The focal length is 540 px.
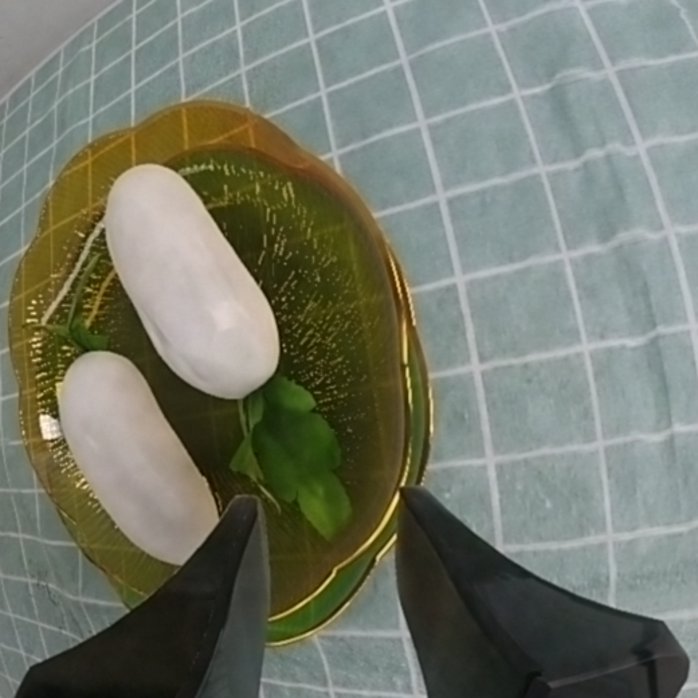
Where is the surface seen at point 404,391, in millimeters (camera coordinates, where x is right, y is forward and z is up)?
(20, 188, -15)

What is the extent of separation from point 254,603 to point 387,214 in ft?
0.636

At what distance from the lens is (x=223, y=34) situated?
298 millimetres

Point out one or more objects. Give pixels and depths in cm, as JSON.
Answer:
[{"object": "white radish", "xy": [218, 341], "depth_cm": 20.4}]

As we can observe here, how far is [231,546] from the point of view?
8.6cm

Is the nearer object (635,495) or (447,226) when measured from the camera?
(635,495)

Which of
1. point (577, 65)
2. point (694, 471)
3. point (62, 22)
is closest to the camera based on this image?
point (694, 471)

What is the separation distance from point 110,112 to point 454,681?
39.9 cm

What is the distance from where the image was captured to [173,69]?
1.028 ft

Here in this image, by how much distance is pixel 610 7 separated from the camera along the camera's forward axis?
0.199 m

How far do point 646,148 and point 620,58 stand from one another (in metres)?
0.046

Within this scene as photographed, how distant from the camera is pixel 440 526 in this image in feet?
0.300

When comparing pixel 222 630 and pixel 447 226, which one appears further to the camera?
pixel 447 226

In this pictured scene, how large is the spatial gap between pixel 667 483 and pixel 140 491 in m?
0.232

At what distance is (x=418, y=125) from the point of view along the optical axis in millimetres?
241

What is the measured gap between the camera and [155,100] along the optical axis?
32.0cm

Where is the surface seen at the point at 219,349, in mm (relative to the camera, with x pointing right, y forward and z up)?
(-50, 205, 0)

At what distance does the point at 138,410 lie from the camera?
0.246m
